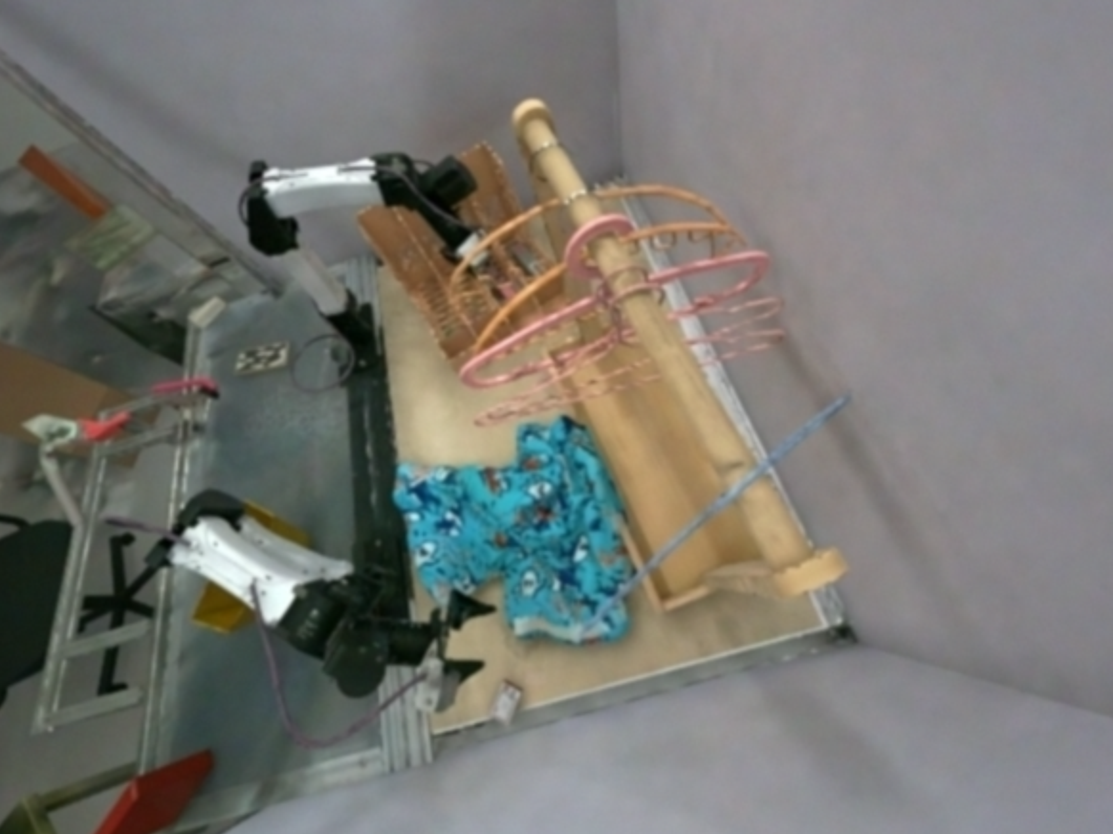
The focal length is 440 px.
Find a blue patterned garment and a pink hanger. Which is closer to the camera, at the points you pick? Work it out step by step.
Blue patterned garment: at (463, 519), depth ≈ 88.2 cm
Pink hanger: at (479, 360), depth ≈ 54.1 cm
Compare the depths: 54.1 < 88.2
Answer: pink hanger
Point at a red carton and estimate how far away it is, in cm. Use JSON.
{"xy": [119, 827], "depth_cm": 68.9}
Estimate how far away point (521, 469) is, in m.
0.868
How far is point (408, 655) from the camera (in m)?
0.599
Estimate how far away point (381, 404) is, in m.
1.068
